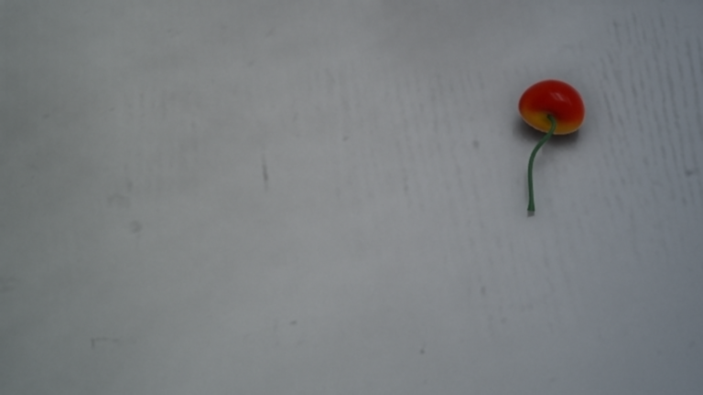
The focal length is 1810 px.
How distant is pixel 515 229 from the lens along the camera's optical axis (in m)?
0.67

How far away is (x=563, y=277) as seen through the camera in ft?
2.15

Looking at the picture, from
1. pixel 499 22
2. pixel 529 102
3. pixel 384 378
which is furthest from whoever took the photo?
pixel 499 22

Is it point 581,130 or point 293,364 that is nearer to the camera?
point 293,364

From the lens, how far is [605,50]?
71.7 centimetres

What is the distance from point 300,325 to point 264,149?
8.3 centimetres

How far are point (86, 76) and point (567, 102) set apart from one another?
0.20 meters

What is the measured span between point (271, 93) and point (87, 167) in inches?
3.09

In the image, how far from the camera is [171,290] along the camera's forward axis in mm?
671

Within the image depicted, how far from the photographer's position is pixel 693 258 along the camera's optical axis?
2.149ft

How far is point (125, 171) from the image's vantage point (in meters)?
0.71

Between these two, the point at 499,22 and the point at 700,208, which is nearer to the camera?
the point at 700,208

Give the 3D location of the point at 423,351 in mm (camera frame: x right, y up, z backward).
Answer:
(26, -55, -644)

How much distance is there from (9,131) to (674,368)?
280 mm

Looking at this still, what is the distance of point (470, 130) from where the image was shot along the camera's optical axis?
0.70m

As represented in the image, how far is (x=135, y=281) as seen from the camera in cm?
67.5

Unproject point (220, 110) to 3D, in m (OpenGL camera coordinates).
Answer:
(-0.052, 0.035, -0.720)
